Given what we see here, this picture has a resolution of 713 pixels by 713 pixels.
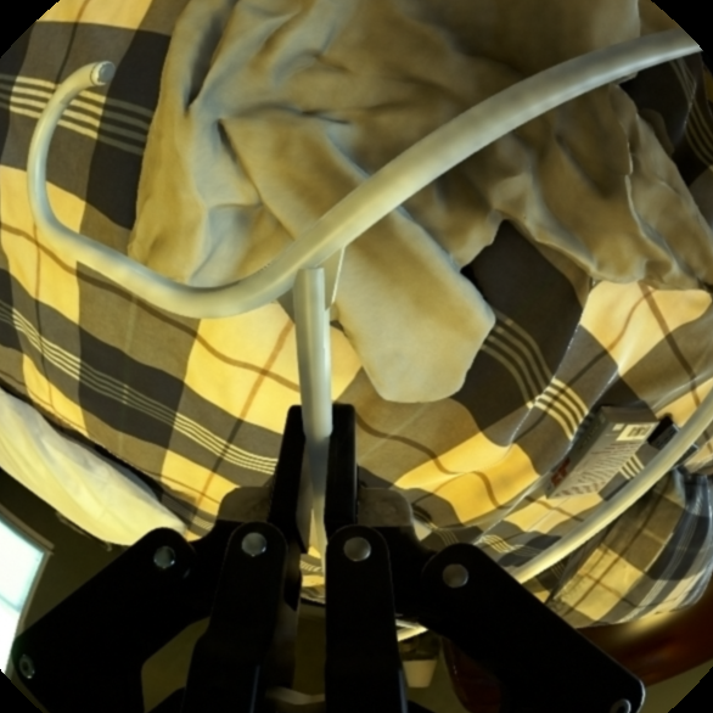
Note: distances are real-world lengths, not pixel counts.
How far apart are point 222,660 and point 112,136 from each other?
31.3cm

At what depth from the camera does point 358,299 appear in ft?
0.72

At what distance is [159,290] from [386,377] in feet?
0.68

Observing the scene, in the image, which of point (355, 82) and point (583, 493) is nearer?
point (355, 82)

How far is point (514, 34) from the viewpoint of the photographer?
4.23 inches

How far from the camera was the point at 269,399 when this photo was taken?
334mm

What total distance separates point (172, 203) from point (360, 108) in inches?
5.23

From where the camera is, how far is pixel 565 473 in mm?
353

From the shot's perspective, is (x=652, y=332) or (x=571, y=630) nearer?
(x=571, y=630)

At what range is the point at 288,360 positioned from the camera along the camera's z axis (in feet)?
0.98

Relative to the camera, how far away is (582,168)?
14.9cm

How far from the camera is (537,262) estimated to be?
21.4 centimetres

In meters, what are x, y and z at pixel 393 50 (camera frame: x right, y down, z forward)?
(0.022, -0.180, 0.129)

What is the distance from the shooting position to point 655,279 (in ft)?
0.59

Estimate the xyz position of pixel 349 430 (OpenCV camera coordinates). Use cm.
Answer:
(-0.2, 1.9, 8.0)

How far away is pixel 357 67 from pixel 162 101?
0.12 m
